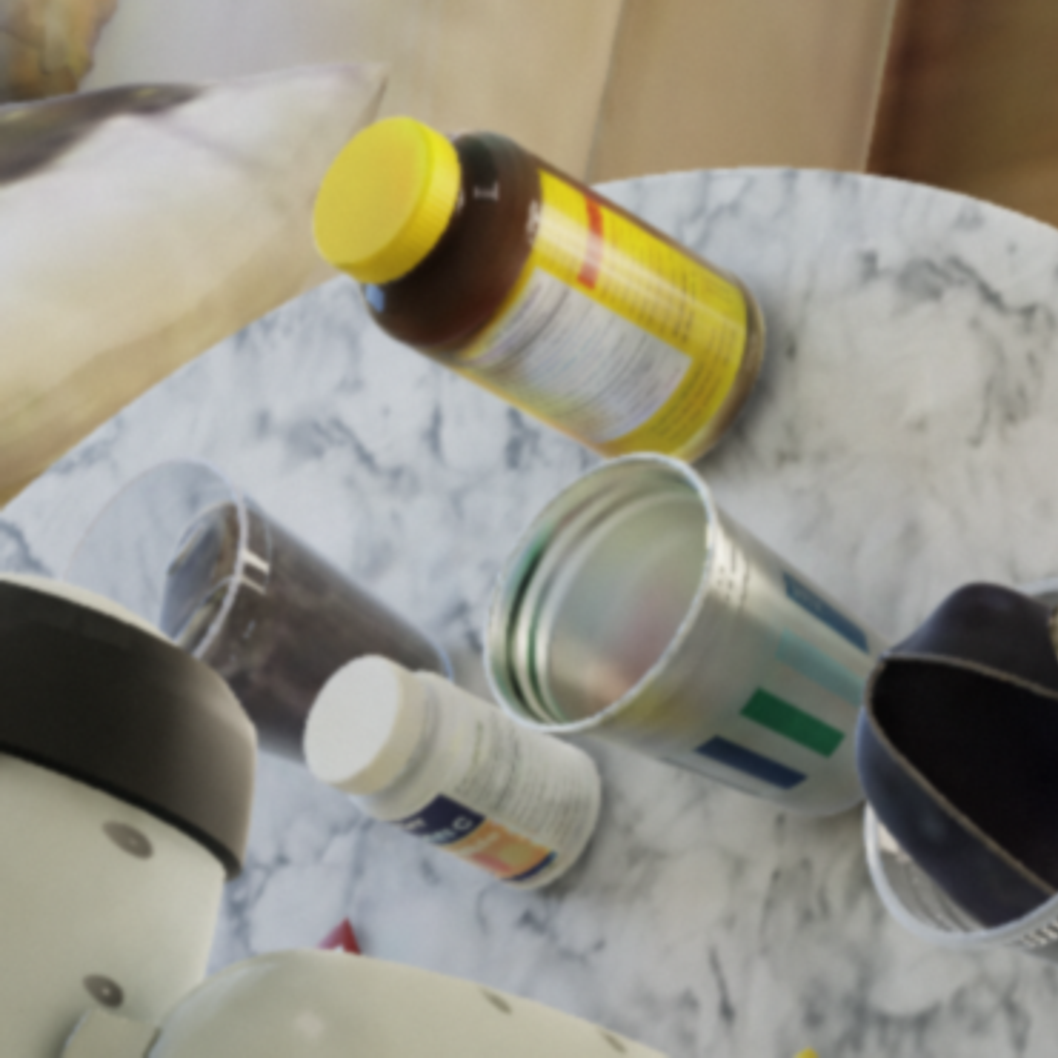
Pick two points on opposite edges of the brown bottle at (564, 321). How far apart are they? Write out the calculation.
Physical span ~ 7.6 cm
Edges: (514, 406), (629, 211)
Span in pixels = sqrt((629 - 514)**2 + (406 - 211)**2) = 226 px
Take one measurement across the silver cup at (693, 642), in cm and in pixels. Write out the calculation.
Physical span ~ 8.2 cm
Edges: (656, 760), (733, 517)
Span in pixels = sqrt((733 - 656)**2 + (760 - 517)**2) = 255 px
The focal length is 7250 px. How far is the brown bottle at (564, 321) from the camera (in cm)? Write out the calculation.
Distance from the camera = focal length * physical span / span in pixels = 7250 * 7.6 / 226 = 243.8 cm
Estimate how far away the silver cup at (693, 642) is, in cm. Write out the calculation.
Distance from the camera = focal length * physical span / span in pixels = 7250 * 8.2 / 255 = 233.1 cm
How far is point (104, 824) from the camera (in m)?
1.52
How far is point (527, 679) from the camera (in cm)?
230.6
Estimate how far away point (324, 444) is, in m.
2.60
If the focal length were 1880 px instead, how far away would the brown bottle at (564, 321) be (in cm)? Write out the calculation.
Distance from the camera = focal length * physical span / span in pixels = 1880 * 7.6 / 226 = 63.2 cm
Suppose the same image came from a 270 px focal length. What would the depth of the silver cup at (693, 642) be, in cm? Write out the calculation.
Distance from the camera = focal length * physical span / span in pixels = 270 * 8.2 / 255 = 8.7 cm
